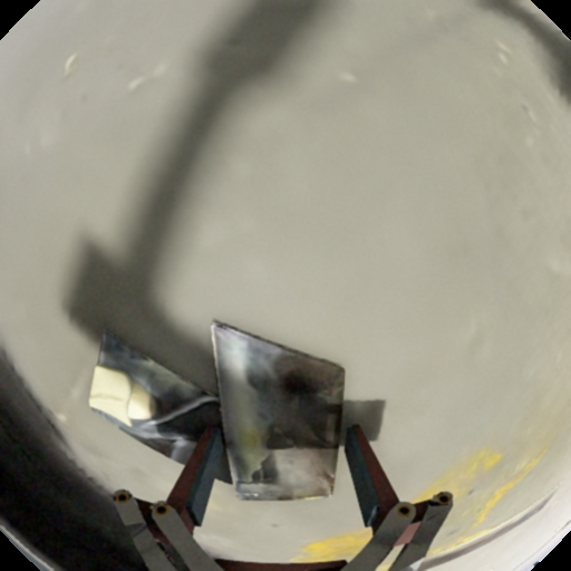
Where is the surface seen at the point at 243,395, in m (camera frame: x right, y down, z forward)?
(-0.022, 0.057, 0.126)

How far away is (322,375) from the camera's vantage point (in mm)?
126

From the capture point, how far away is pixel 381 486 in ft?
0.27

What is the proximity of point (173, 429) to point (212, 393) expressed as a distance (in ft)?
0.14

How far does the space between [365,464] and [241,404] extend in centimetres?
7.1

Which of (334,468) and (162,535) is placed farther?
(334,468)

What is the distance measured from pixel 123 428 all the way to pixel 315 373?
140 mm

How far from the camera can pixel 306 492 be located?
14.0 cm

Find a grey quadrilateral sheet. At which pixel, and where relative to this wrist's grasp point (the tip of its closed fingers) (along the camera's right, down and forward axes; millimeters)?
(315, 417), offset (17, -17, -14)

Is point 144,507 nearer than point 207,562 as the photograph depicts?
No

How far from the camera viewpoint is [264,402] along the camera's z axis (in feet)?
0.42

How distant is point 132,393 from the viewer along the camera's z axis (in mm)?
127

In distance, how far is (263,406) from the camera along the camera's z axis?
129 mm

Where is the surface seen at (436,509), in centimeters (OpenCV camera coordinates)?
(5.8, 8.6, 6.1)

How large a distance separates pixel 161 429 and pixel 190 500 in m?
0.07

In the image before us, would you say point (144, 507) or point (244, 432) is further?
point (244, 432)

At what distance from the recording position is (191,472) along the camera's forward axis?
93 millimetres

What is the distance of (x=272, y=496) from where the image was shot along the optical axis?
141 mm
